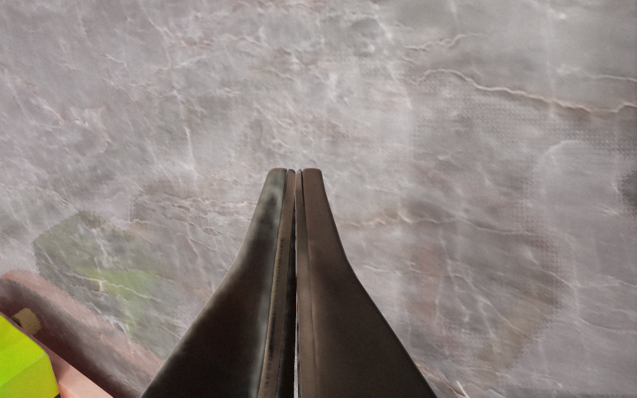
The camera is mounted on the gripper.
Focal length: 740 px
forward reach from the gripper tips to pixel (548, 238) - 5.6 cm
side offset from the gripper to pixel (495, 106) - 5.7 cm to the right
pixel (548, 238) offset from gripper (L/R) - 7.7 cm to the right
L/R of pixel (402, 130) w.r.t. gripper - Right
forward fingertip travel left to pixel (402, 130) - 9.0 cm
